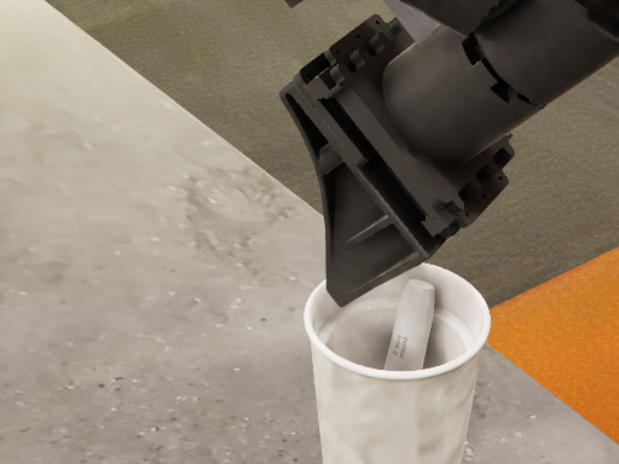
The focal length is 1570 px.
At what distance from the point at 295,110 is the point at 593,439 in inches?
12.67

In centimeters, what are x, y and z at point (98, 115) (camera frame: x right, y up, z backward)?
(-16.2, 8.9, -120.5)

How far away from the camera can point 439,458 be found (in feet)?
2.56

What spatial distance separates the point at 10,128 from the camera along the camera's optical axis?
119.0 cm

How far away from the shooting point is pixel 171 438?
91.3cm

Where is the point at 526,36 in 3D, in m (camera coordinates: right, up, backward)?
(0.088, 0.079, -0.639)

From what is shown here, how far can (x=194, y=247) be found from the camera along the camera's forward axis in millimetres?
1066

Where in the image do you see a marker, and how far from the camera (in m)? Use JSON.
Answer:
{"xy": [410, 349], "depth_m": 0.798}

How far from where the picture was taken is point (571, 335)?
2.52 meters

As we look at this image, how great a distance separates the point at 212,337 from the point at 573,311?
1.66 m

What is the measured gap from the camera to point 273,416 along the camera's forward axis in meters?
0.93

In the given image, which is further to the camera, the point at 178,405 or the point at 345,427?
the point at 178,405

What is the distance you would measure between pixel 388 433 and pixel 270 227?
0.34m

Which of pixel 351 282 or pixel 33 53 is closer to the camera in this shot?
pixel 351 282

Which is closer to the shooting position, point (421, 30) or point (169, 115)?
point (421, 30)

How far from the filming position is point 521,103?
2.173 ft

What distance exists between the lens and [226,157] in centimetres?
115.6

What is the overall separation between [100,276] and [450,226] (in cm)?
39.2
